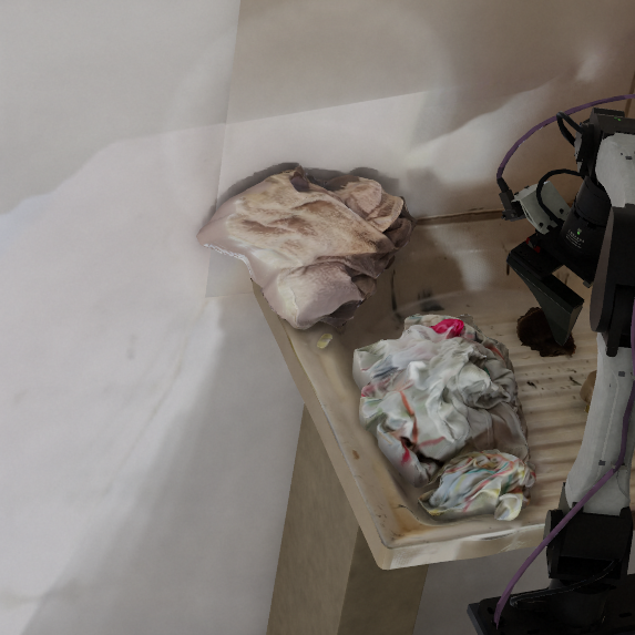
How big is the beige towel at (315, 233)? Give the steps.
True size ≈ 19.7 cm
Edge pixels: (260, 183), (376, 288)
Size in pixels = √((376 − 260)² + (288 − 183)²) = 156 px
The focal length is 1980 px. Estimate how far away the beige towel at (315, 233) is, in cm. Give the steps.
Depth = focal length × true size ÷ size in pixels = 1980 × 19.7 ÷ 156 = 250.0 cm
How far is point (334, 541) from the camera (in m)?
2.701
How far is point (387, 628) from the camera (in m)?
2.767
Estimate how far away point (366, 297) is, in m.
2.484
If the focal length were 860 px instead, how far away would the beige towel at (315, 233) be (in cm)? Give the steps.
Depth = focal length × true size ÷ size in pixels = 860 × 19.7 ÷ 156 = 108.6 cm
